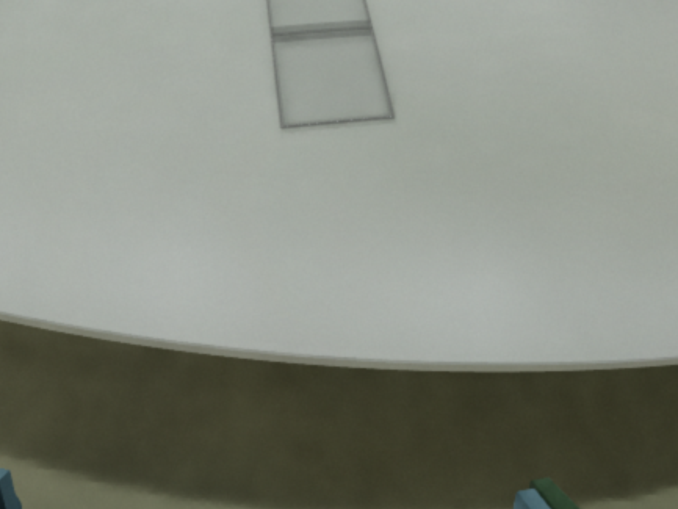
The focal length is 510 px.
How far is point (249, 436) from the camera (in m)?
0.838
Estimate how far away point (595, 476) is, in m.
0.782
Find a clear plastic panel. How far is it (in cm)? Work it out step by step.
Location: (324, 30)
Opposite edges: (271, 46), (375, 34)
Size in pixels = sqrt((375 - 271)^2 + (46 - 34)^2) = 105 px
True size ≈ 5.1 cm
Depth = focal length * true size / size in pixels = 510 * 5.1 / 105 = 24.8 cm
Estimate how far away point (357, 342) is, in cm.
18.1
